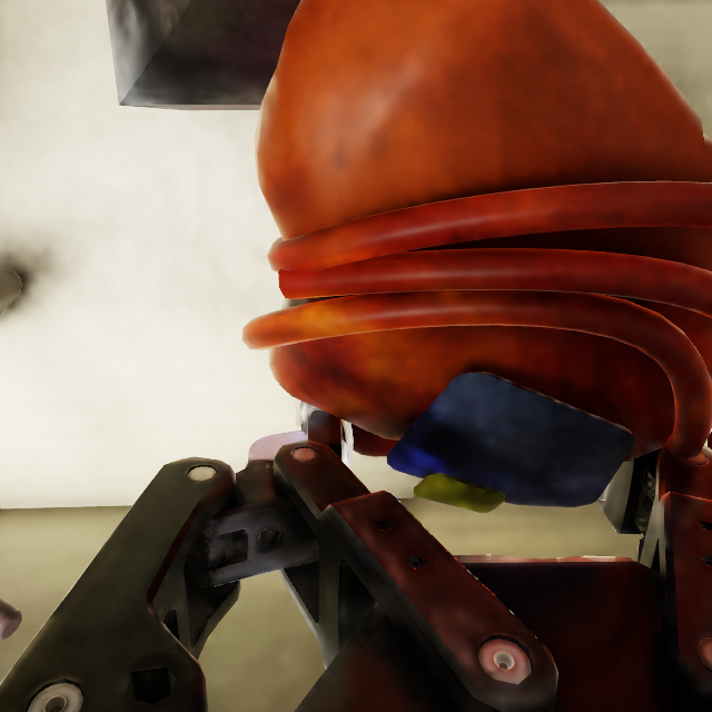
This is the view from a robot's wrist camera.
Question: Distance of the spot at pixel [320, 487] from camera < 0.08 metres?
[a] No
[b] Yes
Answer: [a]

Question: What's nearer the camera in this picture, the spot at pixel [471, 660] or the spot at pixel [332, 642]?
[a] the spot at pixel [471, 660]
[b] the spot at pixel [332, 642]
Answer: [a]

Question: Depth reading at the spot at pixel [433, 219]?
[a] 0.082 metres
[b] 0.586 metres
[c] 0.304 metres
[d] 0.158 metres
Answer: [a]

